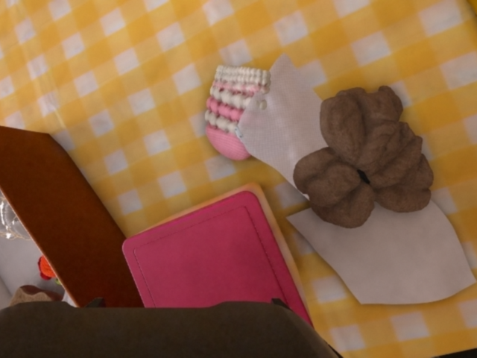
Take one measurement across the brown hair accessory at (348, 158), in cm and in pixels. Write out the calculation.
Real size ~ 11.6 cm
Opposite edges: (293, 174), (422, 138)
Apparent size = sqrt((422 - 293)**2 + (174 - 138)**2) = 134 px
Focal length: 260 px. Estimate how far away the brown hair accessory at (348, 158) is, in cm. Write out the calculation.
Depth = focal length * real size / apparent size = 260 * 11.6 / 134 = 22.5 cm
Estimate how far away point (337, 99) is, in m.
0.214
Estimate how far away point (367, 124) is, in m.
0.223
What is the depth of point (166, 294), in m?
0.199
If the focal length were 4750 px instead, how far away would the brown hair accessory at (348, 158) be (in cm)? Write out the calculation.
Depth = focal length * real size / apparent size = 4750 * 11.6 / 134 = 411.2 cm
